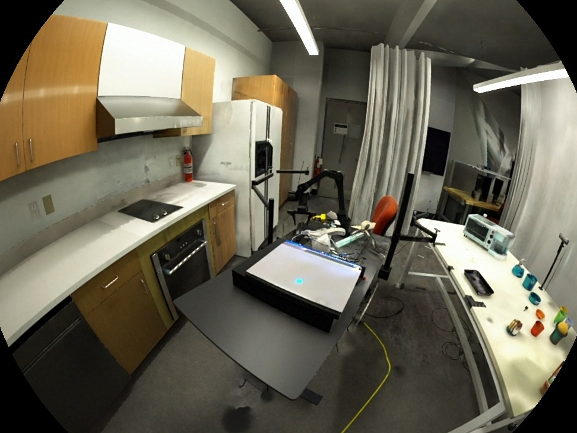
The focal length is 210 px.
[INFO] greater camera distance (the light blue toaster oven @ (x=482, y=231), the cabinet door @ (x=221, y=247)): The cabinet door.
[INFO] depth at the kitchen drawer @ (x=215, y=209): 175cm.
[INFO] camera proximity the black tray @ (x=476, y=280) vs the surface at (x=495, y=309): The surface at (x=495, y=309).
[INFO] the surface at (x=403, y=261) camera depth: 249cm.
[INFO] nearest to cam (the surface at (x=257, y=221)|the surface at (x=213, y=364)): The surface at (x=213, y=364).
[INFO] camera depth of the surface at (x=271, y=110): 213cm.
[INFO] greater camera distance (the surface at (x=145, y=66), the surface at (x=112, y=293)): The surface at (x=145, y=66).
